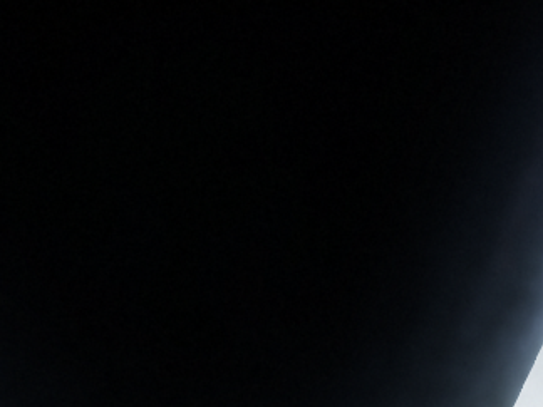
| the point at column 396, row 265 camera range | 5.4 cm |
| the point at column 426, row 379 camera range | 6.3 cm |
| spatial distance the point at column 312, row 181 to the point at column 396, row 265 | 0.9 cm |
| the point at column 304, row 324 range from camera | 5.4 cm |
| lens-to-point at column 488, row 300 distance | 6.1 cm |
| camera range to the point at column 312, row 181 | 4.8 cm |
